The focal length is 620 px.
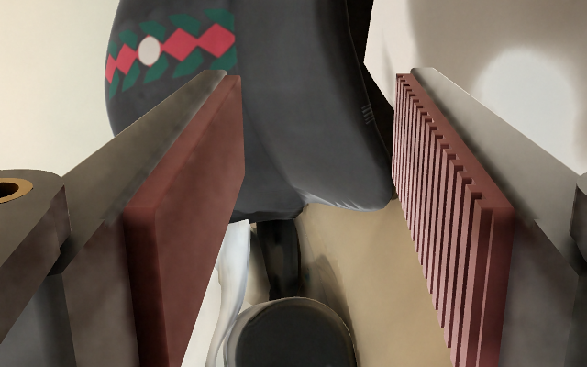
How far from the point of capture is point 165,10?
0.24 m

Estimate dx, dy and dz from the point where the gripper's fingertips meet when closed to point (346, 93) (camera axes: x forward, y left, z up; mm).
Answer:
(51, -10, 15)

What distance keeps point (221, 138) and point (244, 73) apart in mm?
132

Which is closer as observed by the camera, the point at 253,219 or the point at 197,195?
the point at 197,195

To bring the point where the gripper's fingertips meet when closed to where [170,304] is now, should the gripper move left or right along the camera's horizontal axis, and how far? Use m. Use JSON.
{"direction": "left", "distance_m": 0.018}

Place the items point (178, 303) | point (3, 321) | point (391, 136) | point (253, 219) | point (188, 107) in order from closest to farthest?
1. point (3, 321)
2. point (178, 303)
3. point (188, 107)
4. point (391, 136)
5. point (253, 219)

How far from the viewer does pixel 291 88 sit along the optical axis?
0.663 ft

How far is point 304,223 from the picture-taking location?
0.32m

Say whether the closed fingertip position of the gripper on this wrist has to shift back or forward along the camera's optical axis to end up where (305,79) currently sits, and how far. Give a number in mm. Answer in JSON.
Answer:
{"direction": "forward", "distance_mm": 68}

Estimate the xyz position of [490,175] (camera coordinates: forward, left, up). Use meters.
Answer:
(0.065, -0.021, 0.001)

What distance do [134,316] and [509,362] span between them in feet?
0.12

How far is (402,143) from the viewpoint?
0.367ft

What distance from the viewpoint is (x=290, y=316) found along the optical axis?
268mm

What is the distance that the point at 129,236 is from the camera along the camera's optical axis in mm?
59

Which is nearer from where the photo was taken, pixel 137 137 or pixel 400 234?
pixel 137 137

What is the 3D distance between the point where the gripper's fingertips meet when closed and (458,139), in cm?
4.9

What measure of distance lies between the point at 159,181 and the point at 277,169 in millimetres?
196

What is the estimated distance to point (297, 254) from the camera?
321mm

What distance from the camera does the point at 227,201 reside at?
104 mm

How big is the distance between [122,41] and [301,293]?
161 mm

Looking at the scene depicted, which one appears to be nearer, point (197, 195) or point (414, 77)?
point (197, 195)

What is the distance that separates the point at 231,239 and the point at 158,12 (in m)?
0.12

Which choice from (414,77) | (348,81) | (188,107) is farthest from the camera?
(348,81)

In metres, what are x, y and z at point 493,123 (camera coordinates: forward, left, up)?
(0.082, -0.026, 0.008)

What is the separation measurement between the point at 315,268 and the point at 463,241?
247mm

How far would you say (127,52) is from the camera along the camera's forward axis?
25.6 cm

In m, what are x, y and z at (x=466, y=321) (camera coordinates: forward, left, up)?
(0.063, -0.018, -0.014)
